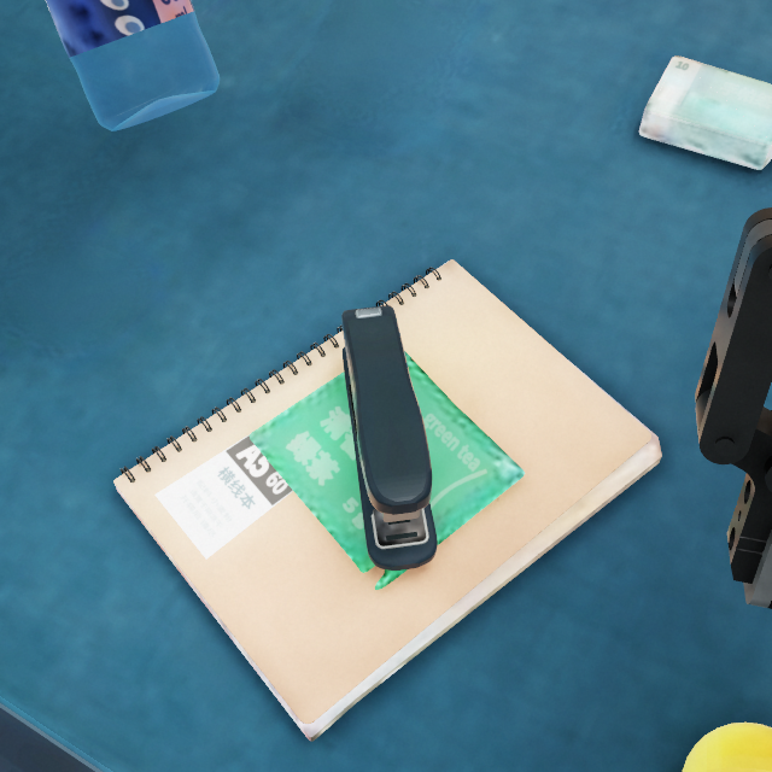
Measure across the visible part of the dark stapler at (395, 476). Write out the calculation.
Physical size ~ 12.4 cm
Endpoints: (373, 306), (407, 569)
Apparent size = sqrt((407 - 373)**2 + (569 - 306)**2) = 265 px
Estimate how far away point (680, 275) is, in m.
0.58
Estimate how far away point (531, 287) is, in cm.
57.2
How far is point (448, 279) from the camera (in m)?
0.56
